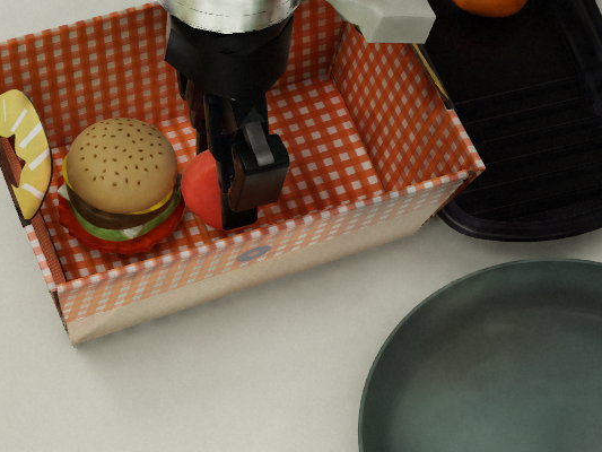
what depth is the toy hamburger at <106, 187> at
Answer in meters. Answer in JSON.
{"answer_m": 1.47}
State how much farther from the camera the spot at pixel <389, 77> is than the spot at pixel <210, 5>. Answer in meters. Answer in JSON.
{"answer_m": 0.20}
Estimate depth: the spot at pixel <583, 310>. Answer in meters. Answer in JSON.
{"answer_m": 1.52}
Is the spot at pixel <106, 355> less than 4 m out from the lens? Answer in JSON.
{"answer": true}
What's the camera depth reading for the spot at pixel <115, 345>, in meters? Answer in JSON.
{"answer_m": 1.50}
